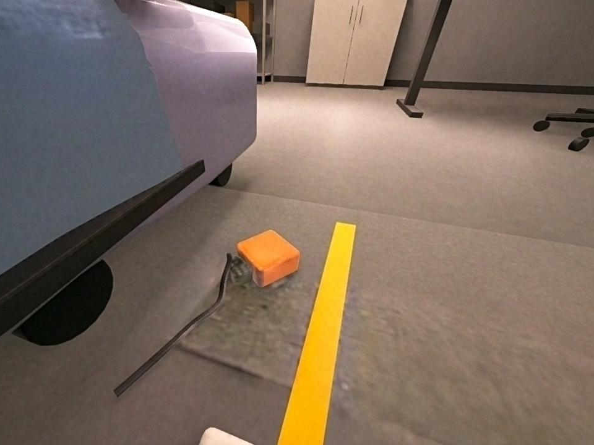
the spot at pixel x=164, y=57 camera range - 27.1 centimeters.
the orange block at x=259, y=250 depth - 41.1 centimeters.
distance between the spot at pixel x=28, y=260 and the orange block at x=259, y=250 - 29.5 centimeters.
